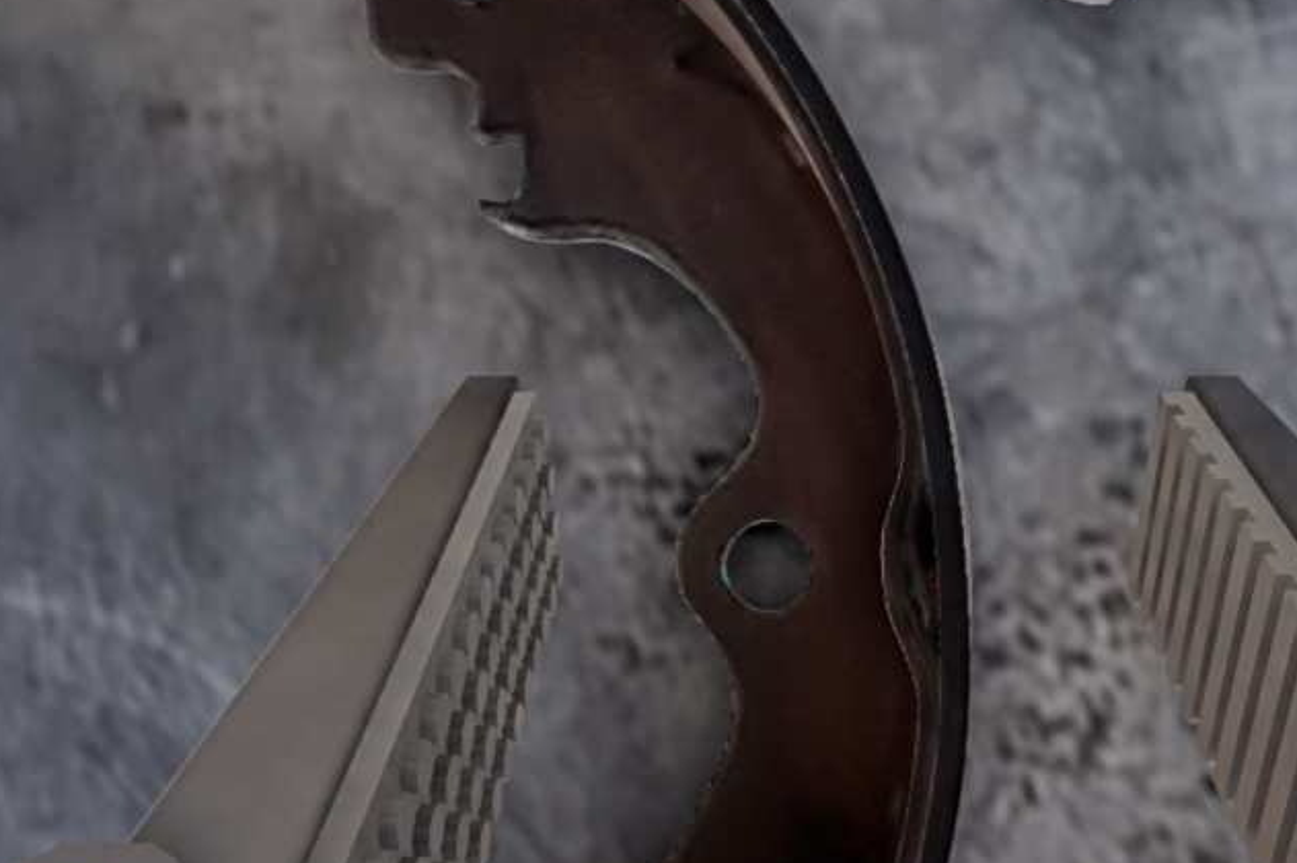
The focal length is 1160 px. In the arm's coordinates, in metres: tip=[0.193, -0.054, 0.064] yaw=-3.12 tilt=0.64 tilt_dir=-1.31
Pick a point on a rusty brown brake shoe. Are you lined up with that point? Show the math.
Rusty brown brake shoe: at (732, 188)
Going straight down, the gripper lands at: (870, 489)
Gap right in the picture ~ -0.017 m
Gap up in the picture ~ 0.037 m
Picture right, in the arm's axes = (cos(yaw), sin(yaw)) = (cos(-3.12), sin(-3.12)) = (-1.000, -0.022)
Picture up, in the arm's axes = (-sin(yaw), cos(yaw)) = (0.022, -1.000)
Move = gap right * picture right + gap up * picture up = -0.017 * (-1.000, -0.022) + 0.037 * (0.022, -1.000) = (0.018, -0.037) m
Target = tip + move = (0.193, -0.054) + (0.018, -0.037) = (0.211, -0.091) m
Distance to move = sqrt(0.018**2 + (-0.037)**2) = 0.041 m
Lined up (within 0.02 m)? 0.041 >= 0.02, so no
